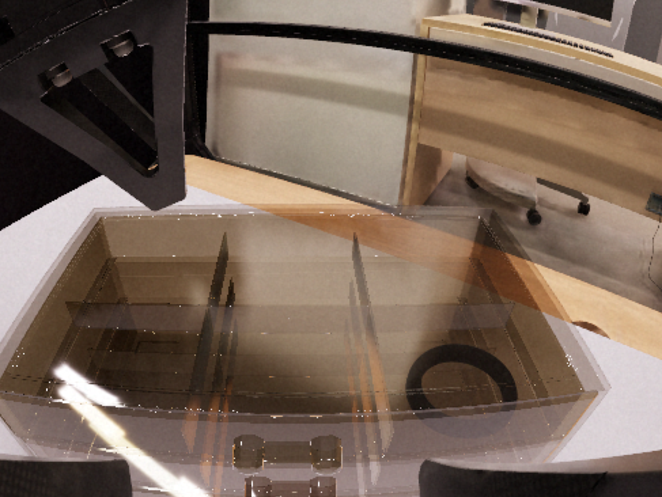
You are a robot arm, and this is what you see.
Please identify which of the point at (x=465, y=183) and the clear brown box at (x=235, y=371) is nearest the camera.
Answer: The clear brown box at (x=235, y=371).
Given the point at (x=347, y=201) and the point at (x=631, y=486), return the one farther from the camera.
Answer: The point at (x=347, y=201).
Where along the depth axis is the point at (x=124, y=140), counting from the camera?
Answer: 64.0 in.
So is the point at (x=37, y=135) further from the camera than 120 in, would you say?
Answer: No.
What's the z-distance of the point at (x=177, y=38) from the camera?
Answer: 4.3 in.
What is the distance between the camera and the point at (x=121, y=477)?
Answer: 3.0 in.
